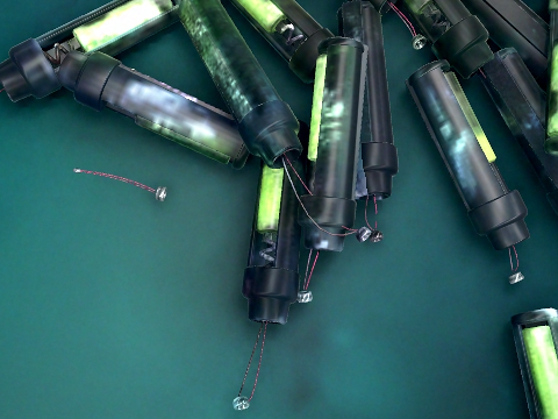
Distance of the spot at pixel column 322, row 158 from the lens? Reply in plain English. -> The distance between the camera and the spot at pixel column 322, row 158 comes out to 33.5 centimeters.
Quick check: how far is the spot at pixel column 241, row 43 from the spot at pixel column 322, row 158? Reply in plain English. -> The real-world distance between the spot at pixel column 241, row 43 and the spot at pixel column 322, row 158 is approximately 7.3 centimeters.
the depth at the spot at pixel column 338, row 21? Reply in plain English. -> In this image, the depth of the spot at pixel column 338, row 21 is roughly 37.2 centimeters.
